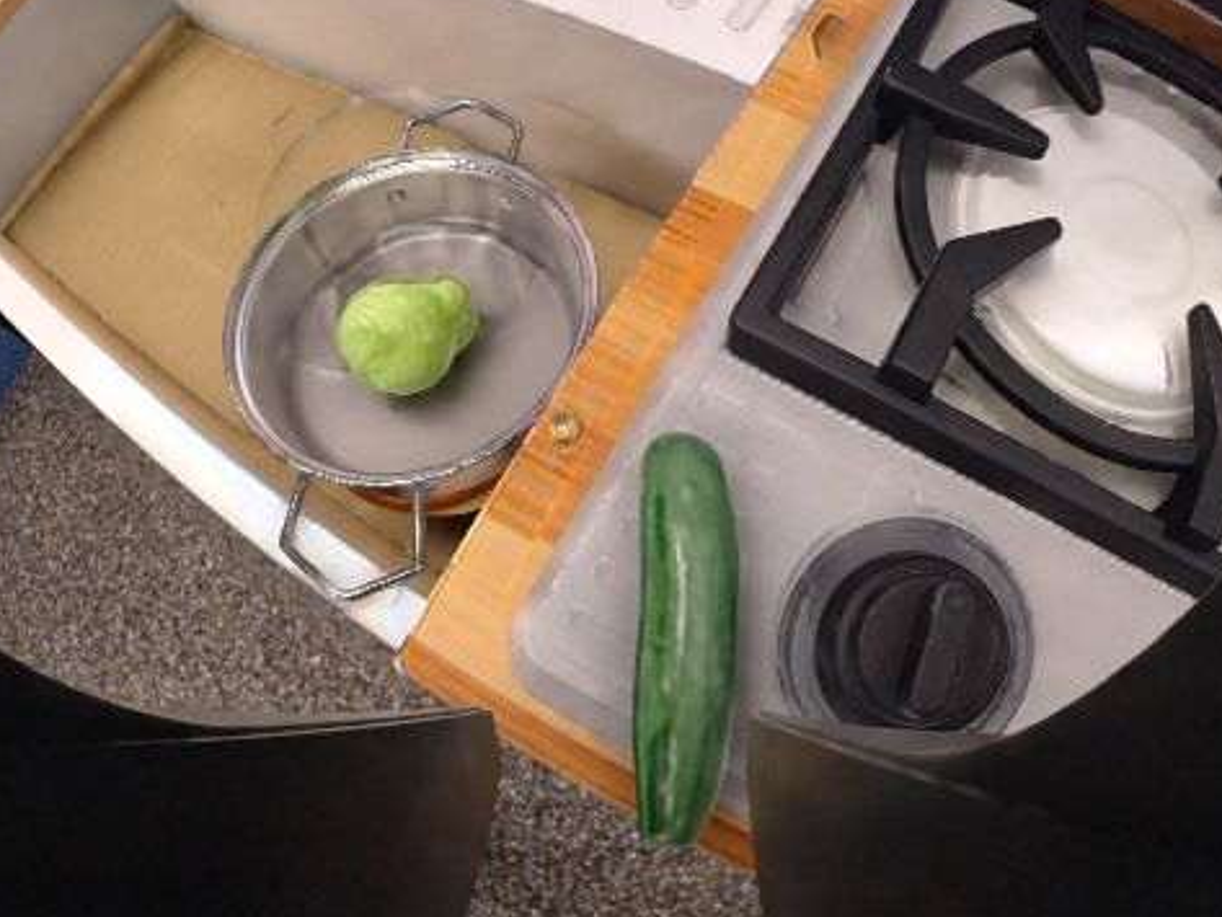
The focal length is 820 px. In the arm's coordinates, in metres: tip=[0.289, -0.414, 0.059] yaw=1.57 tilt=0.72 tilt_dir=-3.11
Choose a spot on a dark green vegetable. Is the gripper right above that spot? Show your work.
Dark green vegetable: at (696, 556)
Where the gripper would land: (637, 725)
Offset right in the image ≈ 0.010 m
Offset up in the image ≈ 0.028 m
Image right, in the arm's axes = (cos(yaw), sin(yaw)) = (cos(1.57), sin(1.57)) = (0.001, 1.000)
Image up, in the arm's axes = (-sin(yaw), cos(yaw)) = (-1.000, 0.001)
Move = offset right · image right + offset up · image up = 0.010 · (0.001, 1.000) + 0.028 · (-1.000, 0.001) = (-0.028, 0.010) m
Target = tip + move = (0.289, -0.414) + (-0.028, 0.010) = (0.261, -0.404) m
Distance to move = √((-0.028)² + 0.010²) = 0.030 m
Lined up (within 0.02 m)? 0.030 ≥ 0.02, so no
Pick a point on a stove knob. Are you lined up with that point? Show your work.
Stove knob: at (902, 608)
Where the gripper would land: (637, 725)
Offset right in the image ≈ 0.044 m
Offset up in the image ≈ 0.018 m
Image right, in the arm's axes = (cos(yaw), sin(yaw)) = (cos(1.57), sin(1.57)) = (0.001, 1.000)
Image up, in the arm's axes = (-sin(yaw), cos(yaw)) = (-1.000, 0.001)
Move = offset right · image right + offset up · image up = 0.044 · (0.001, 1.000) + 0.018 · (-1.000, 0.001) = (-0.018, 0.044) m
Target = tip + move = (0.289, -0.414) + (-0.018, 0.044) = (0.271, -0.370) m
Distance to move = √((-0.018)² + 0.044²) = 0.048 m
Lined up (within 0.02 m)? 0.048 ≥ 0.02, so no
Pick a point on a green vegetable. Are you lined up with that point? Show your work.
Green vegetable: at (409, 350)
Where the gripper would land: (637, 725)
Offset right in the image ≈ -0.058 m
Offset up in the image ≈ 0.080 m
Image right, in the arm's axes = (cos(yaw), sin(yaw)) = (cos(1.57), sin(1.57)) = (0.001, 1.000)
Image up, in the arm's axes = (-sin(yaw), cos(yaw)) = (-1.000, 0.001)
Move = offset right · image right + offset up · image up = -0.058 · (0.001, 1.000) + 0.080 · (-1.000, 0.001) = (-0.080, -0.058) m
Target = tip + move = (0.289, -0.414) + (-0.080, -0.058) = (0.209, -0.472) m
Distance to move = √((-0.080)² + (-0.058)²) = 0.099 m
Lined up (within 0.02 m)? 0.099 ≥ 0.02, so no
